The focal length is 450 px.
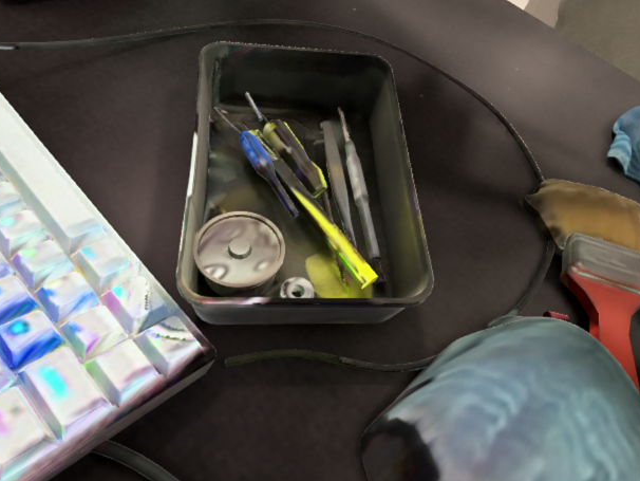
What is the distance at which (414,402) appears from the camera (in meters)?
0.19

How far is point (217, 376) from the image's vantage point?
0.20m

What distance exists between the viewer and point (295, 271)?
234mm

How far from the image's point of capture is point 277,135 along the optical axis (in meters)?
0.26

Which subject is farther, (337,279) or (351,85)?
(351,85)

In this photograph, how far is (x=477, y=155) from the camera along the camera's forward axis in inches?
11.98

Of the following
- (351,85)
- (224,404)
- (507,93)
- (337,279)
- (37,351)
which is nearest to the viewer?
(37,351)

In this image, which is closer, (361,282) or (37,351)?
(37,351)

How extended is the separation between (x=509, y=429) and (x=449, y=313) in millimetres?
70

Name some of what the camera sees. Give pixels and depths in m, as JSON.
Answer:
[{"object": "paint brush", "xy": [593, 243], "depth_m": 0.263}, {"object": "yellow black screwdriver", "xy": [314, 176], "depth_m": 0.245}, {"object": "grey precision screwdriver", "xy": [354, 178], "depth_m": 0.262}]

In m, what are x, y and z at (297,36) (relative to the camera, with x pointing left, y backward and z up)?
(0.017, -0.334, 0.149)

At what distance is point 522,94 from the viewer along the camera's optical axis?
345mm

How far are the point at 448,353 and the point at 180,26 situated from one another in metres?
0.28

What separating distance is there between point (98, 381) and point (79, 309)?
3.2 cm

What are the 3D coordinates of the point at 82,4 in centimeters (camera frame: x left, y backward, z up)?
(16.4, -31.1, 16.2)

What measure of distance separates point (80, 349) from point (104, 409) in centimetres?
2.6

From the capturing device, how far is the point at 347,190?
0.27m

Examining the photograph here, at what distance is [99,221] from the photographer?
0.689 ft
